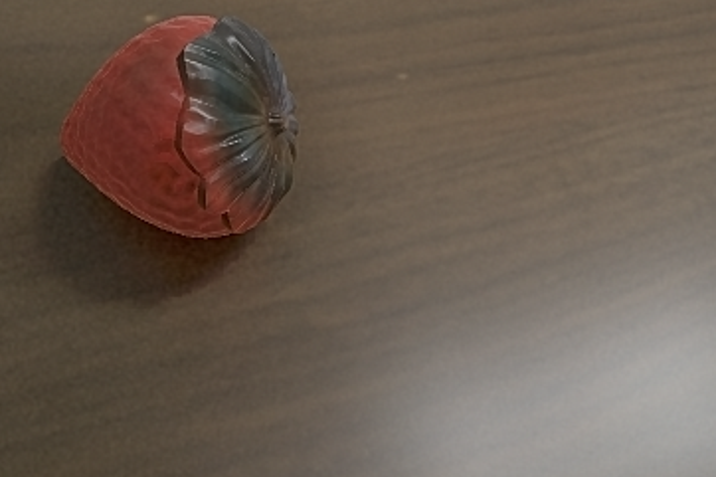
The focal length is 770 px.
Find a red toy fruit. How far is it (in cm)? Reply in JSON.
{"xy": [202, 165], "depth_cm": 13.4}
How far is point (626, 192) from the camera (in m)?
0.177
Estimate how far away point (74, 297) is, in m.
0.159
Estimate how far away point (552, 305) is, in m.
0.163
